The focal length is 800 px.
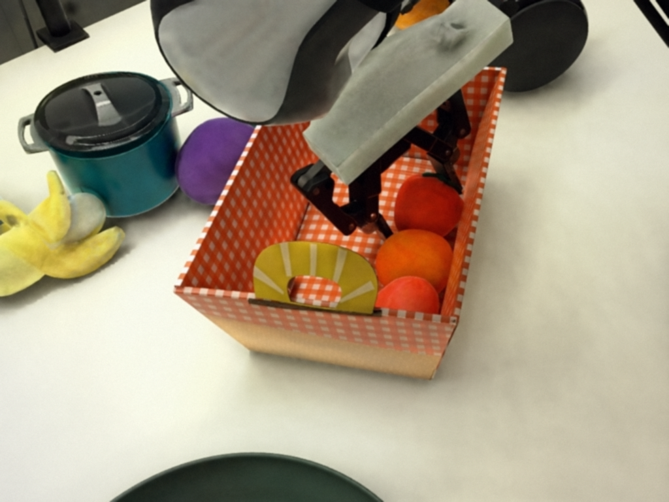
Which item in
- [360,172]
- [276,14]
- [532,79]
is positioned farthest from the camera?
[532,79]

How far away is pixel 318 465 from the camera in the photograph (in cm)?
48.1

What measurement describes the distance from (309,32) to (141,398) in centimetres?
35.6

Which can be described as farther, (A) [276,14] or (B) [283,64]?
(B) [283,64]

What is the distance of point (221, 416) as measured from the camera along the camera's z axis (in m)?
0.560

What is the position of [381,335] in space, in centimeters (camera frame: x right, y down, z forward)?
(3.0, 5.4, 50.8)

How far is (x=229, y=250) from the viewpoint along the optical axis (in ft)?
1.841

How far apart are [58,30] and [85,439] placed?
0.527 meters

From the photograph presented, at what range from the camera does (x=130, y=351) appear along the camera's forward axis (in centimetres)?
60.5

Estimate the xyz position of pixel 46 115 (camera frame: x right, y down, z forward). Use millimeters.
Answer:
(-238, -112, 661)

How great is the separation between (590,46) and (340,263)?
0.470 meters

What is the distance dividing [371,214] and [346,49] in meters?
0.273

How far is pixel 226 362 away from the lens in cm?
59.0

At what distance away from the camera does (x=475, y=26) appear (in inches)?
17.98

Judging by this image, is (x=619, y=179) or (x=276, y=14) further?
(x=619, y=179)

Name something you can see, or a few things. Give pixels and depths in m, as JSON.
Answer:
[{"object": "yellow plush banana", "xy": [51, 235], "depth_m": 0.635}]

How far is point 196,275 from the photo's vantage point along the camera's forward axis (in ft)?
1.724

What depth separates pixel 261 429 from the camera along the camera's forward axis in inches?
21.64
